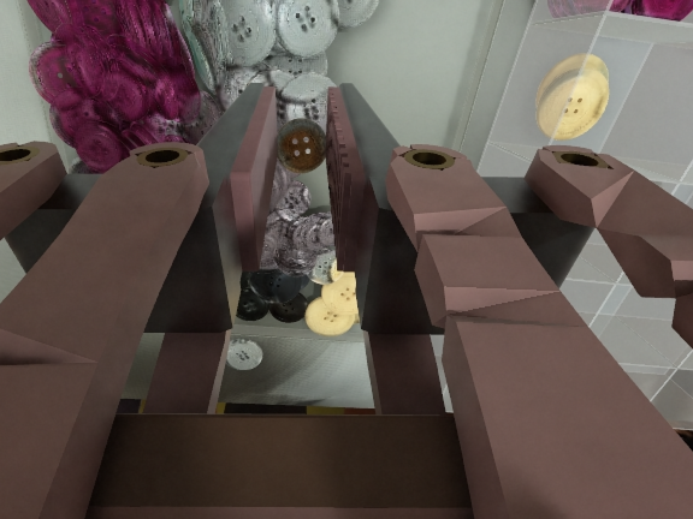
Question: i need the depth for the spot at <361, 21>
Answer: Roughly 14.9cm.

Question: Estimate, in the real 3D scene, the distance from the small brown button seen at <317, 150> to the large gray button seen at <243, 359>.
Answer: Roughly 17.1cm.

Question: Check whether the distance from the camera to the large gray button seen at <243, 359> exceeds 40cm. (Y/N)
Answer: N.

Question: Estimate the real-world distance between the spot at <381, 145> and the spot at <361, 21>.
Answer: Roughly 11.6cm.

